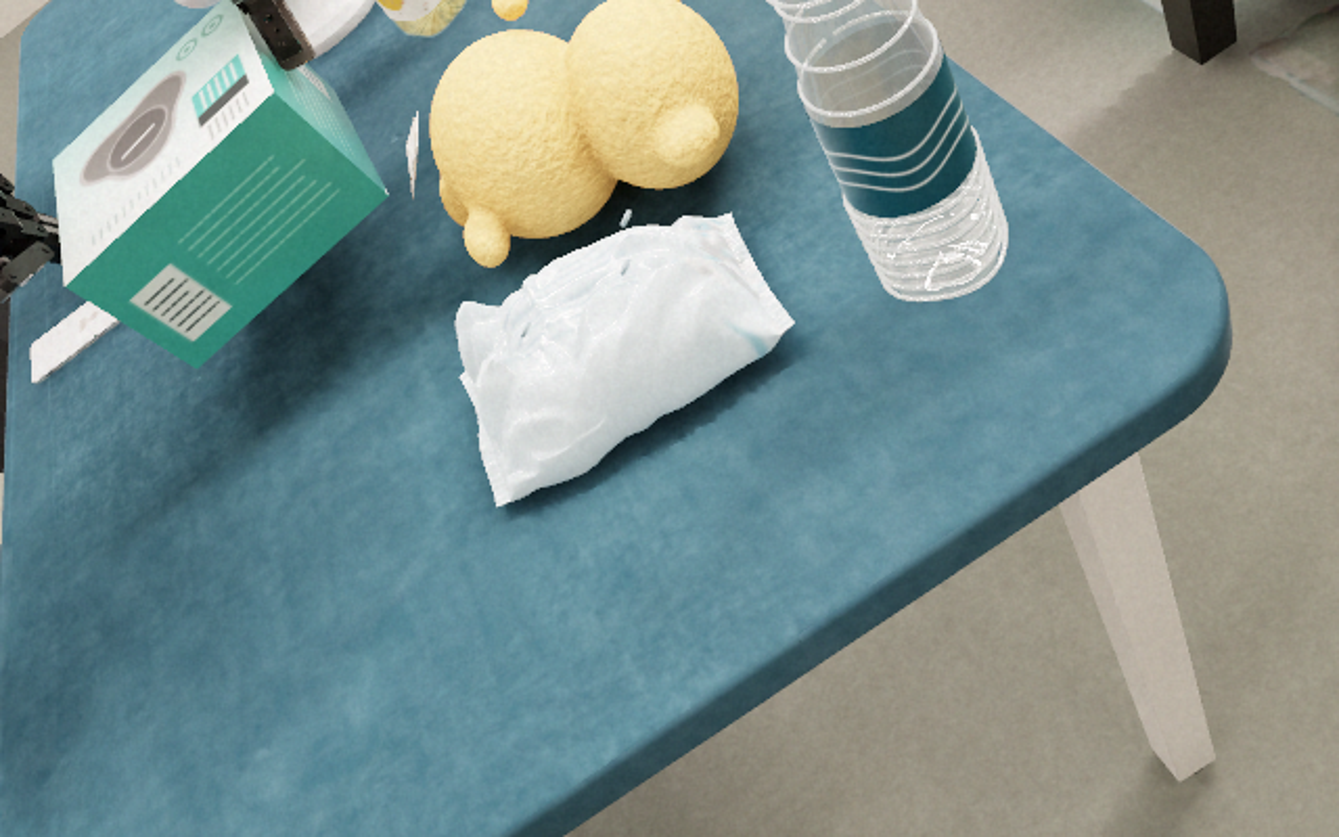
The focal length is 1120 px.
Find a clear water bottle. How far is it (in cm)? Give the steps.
Pixel: (938, 166)
Endpoints: (828, 162), (964, 108)
Size in the image = √((964 − 828)² + (162 − 108)²) = 146 px
Actual size ≈ 6.1 cm
Depth = focal length × actual size ÷ size in the image = 1120 × 6.1 ÷ 146 = 46.8 cm
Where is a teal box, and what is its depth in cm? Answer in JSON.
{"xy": [227, 130], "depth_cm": 63.1}
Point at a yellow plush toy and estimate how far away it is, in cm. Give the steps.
Pixel: (588, 114)
Endpoints: (439, 173), (725, 49)
Size in the image = √((725 − 439)² + (173 − 49)²) = 312 px
Actual size ≈ 17.9 cm
Depth = focal length × actual size ÷ size in the image = 1120 × 17.9 ÷ 312 = 64.3 cm
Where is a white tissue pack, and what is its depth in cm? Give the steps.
Pixel: (603, 369)
Endpoints: (476, 409), (761, 277)
Size in the image = √((761 − 476)² + (409 − 277)²) = 314 px
Actual size ≈ 16.7 cm
Depth = focal length × actual size ÷ size in the image = 1120 × 16.7 ÷ 314 = 59.6 cm
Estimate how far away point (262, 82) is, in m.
0.638
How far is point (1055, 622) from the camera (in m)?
1.177
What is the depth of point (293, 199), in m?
0.668
